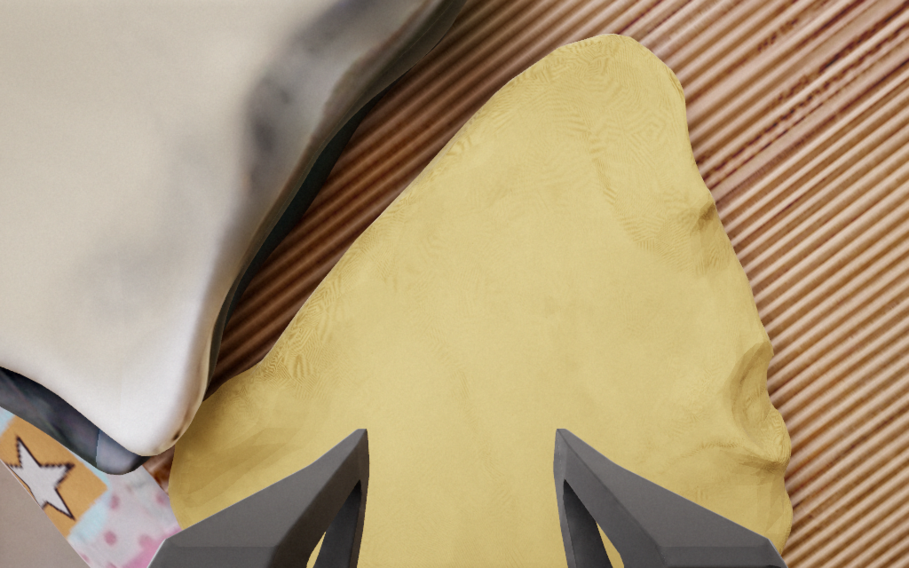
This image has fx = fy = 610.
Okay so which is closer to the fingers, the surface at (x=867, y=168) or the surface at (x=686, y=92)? The surface at (x=686, y=92)
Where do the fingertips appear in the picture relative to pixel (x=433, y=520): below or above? Above
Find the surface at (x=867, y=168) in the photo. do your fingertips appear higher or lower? Lower
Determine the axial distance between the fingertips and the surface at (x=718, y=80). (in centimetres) 16.4 cm
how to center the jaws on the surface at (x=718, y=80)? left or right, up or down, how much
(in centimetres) Right: 12.3 cm, up: 8.7 cm
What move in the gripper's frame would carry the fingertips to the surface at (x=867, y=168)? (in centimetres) Right: 19.5 cm, up: 4.8 cm, forward: 15.2 cm
